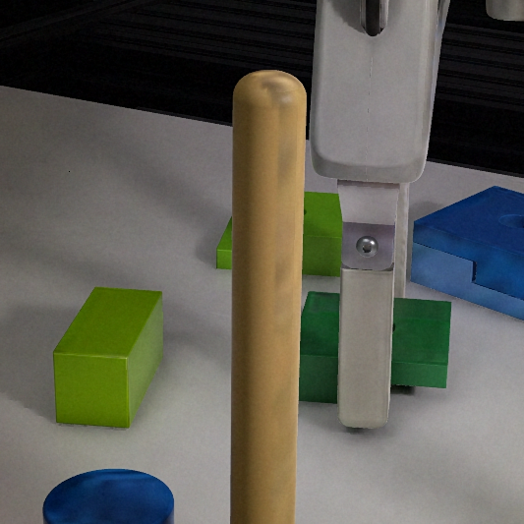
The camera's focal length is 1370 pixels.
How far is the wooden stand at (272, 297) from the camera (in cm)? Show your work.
Real size ≈ 1.3 cm
Edge pixels: (231, 296), (300, 298)
Apparent size = √((300 − 231)² + (298 − 296)²) = 69 px
Depth = focal length × real size / apparent size = 1370 × 1.3 / 69 = 25.8 cm
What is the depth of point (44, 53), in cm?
107.4
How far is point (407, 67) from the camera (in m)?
0.403
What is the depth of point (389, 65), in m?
0.403
